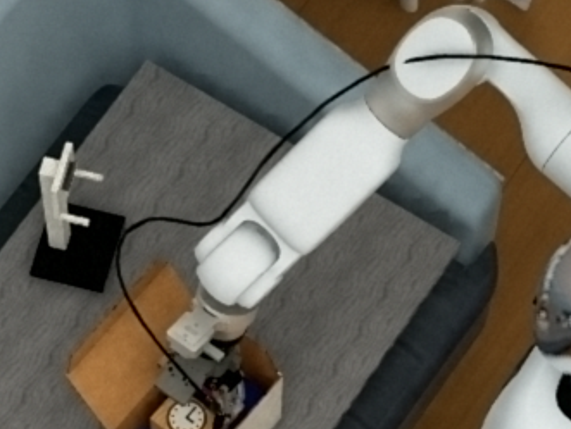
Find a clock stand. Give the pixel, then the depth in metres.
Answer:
[69,245], 3.632 metres

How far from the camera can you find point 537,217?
430.9 cm

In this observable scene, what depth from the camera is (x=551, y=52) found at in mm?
4435

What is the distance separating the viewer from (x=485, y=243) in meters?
3.828

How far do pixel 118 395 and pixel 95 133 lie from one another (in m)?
0.480

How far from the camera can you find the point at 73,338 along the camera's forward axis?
11.776 feet

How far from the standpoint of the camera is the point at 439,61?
9.897 ft

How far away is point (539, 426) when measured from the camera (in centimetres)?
282.8

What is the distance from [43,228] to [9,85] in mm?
198

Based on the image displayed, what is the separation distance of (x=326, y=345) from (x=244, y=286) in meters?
0.462

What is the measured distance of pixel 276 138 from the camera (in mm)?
3720

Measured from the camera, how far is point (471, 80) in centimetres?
302.7

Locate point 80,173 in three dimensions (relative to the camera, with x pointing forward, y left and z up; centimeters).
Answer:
(351.0, 26.0, 5.3)

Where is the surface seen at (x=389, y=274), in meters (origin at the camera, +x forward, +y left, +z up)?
(3.636, -0.135, -0.079)

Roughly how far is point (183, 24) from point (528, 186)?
817mm
